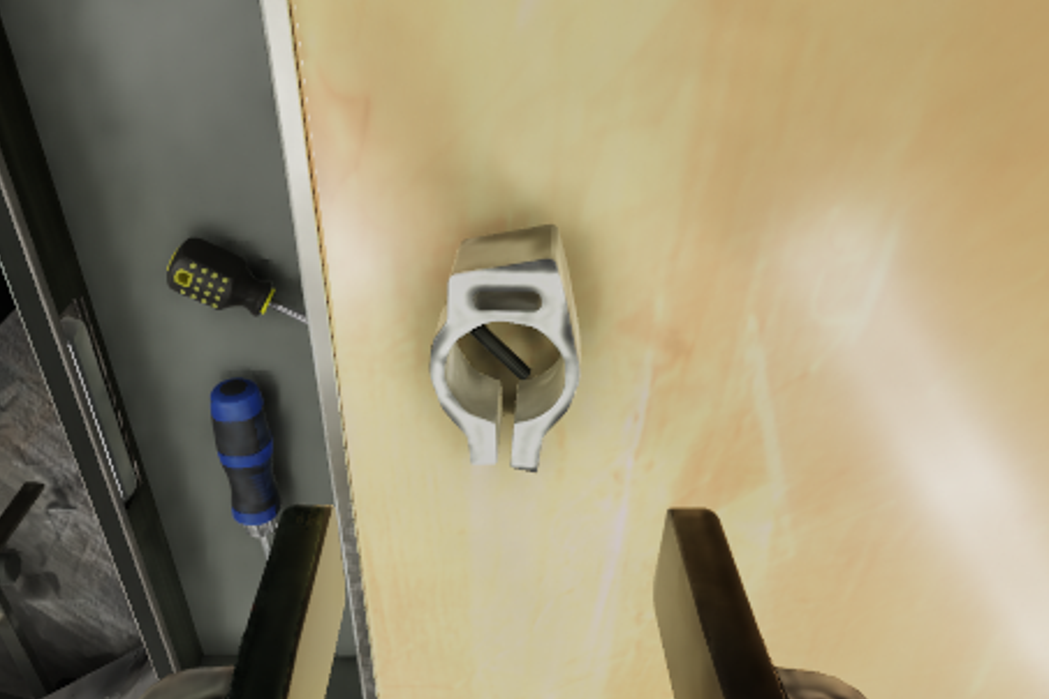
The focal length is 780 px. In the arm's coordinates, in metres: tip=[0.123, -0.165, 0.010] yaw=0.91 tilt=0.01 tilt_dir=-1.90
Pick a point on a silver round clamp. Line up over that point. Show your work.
Silver round clamp: at (526, 283)
Where the gripper would land: (498, 355)
Gap right in the picture: about 0.005 m
Gap up in the picture: about 0.021 m
Picture right, in the arm's axes = (cos(yaw), sin(yaw)) = (cos(0.91), sin(0.91)) = (0.614, 0.790)
Picture up, in the arm's axes = (-sin(yaw), cos(yaw)) = (-0.790, 0.614)
Move = gap right * picture right + gap up * picture up = 0.005 * (0.614, 0.790) + 0.021 * (-0.790, 0.614) = (-0.014, 0.017) m
Goal = tip + move = (0.123, -0.165) + (-0.014, 0.017) = (0.109, -0.148) m
Length of the move = sqrt((-0.014)^2 + 0.017^2) = 0.022 m
Already lined up (within 0.02 m)? 0.022 >= 0.02, so no
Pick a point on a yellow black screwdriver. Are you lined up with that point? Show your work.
Yellow black screwdriver: at (200, 267)
Where the gripper would land: (498, 355)
Gap right in the picture: about -0.172 m
Gap up in the picture: about -0.122 m (measured parallel to the ground, though from here the point appears above the landing spot)
Picture right, in the arm's axes = (cos(yaw), sin(yaw)) = (cos(0.91), sin(0.91)) = (0.614, 0.790)
Picture up, in the arm's axes = (-sin(yaw), cos(yaw)) = (-0.790, 0.614)
Move = gap right * picture right + gap up * picture up = -0.172 * (0.614, 0.790) + (-0.122) * (-0.790, 0.614) = (-0.009, -0.211) m
Goal = tip + move = (0.123, -0.165) + (-0.009, -0.211) = (0.114, -0.376) m
Length of the move = sqrt((-0.009)^2 + (-0.211)^2) = 0.211 m
Lined up (within 0.02 m)? 0.211 >= 0.02, so no
